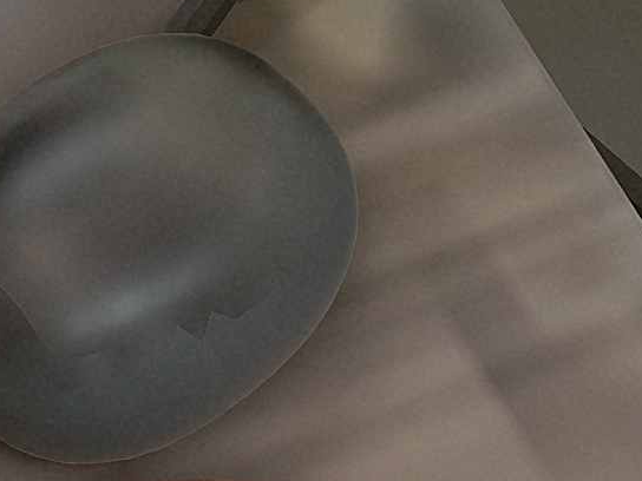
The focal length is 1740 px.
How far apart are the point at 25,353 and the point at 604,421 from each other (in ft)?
0.28

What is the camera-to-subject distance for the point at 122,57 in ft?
0.76

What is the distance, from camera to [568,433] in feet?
0.81

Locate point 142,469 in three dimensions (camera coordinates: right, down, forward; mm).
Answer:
(-24, 30, 230)

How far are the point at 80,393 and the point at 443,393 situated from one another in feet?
0.19

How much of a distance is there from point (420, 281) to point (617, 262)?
0.03 metres

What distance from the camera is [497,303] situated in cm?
25.4

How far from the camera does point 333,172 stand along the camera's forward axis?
0.23 meters

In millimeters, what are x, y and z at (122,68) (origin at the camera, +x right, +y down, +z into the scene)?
(-26, -22, 228)

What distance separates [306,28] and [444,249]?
4.3 cm

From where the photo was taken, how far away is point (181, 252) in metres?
0.21

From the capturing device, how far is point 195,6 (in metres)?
0.26

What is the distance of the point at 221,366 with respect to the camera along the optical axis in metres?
0.22

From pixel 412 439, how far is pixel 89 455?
46 mm

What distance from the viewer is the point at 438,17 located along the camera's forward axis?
0.28m

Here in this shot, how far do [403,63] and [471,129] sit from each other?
15 millimetres

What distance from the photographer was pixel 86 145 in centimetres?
21.9

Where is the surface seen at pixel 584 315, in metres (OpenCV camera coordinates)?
(0.039, 0.011, 0.256)
